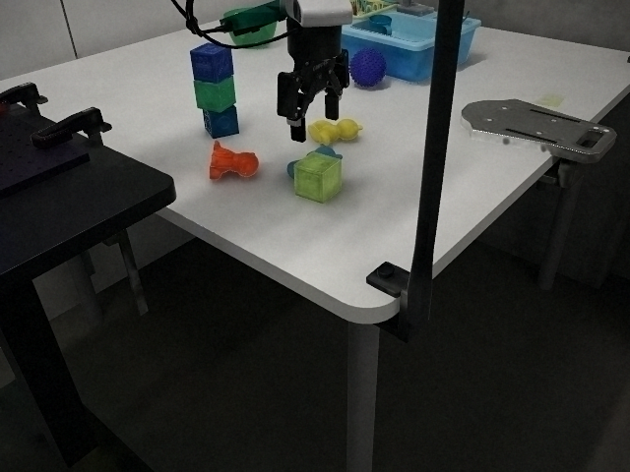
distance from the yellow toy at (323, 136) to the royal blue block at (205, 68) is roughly 9.6 in
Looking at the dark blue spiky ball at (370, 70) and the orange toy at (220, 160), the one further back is the dark blue spiky ball.
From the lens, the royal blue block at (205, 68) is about 39.8 in away.
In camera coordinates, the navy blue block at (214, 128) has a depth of 42.0 in.
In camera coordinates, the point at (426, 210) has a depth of 23.6 in.
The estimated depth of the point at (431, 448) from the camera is 53.1 in.
